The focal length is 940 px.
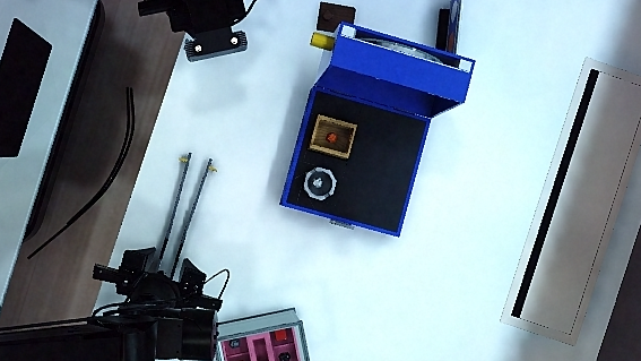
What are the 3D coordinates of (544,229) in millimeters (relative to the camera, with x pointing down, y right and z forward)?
(70, 322, 1357)

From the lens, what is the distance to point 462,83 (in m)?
1.128

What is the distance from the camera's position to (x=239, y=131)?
4.304 ft

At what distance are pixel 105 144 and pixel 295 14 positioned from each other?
2.759 ft

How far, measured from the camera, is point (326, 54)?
3.960 feet

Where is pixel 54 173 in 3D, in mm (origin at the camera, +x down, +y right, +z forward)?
(-14, -548, 1929)

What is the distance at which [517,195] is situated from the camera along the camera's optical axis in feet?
4.442

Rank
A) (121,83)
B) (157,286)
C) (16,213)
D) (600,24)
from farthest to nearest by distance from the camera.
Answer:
(121,83) → (600,24) → (16,213) → (157,286)

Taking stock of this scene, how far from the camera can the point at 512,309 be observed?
135.0 cm

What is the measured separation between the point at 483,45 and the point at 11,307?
120.1 cm

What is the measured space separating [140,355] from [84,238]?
1040mm

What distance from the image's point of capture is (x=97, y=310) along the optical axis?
1.022 meters

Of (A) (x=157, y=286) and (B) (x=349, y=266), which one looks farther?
(B) (x=349, y=266)

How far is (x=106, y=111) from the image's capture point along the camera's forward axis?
2.029 m

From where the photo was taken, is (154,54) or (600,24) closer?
(600,24)

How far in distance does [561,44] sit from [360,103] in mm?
316

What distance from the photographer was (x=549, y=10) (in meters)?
1.362
